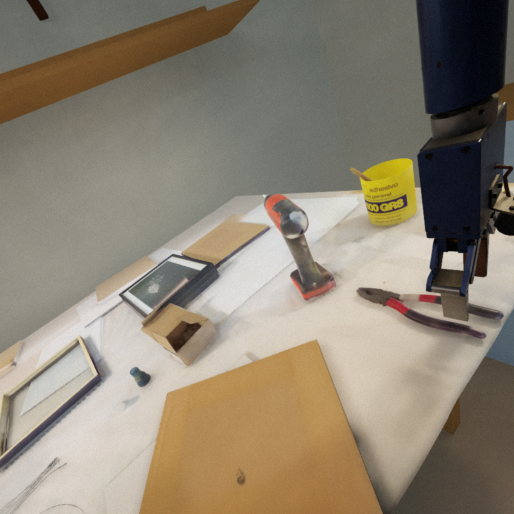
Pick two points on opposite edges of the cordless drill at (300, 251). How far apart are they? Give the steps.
Physical size ≈ 20.0 cm
Edge pixels: (275, 193), (320, 296)
Size in the image = √((320 − 275)² + (296 − 193)²) = 112 px
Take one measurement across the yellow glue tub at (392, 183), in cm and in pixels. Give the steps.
Physical size ≈ 14.5 cm
Edge pixels: (384, 161), (398, 223)
Size in the image = √((398 − 384)² + (223 − 161)²) = 64 px
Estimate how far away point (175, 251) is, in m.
1.052
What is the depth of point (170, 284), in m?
0.720
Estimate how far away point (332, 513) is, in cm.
24.2
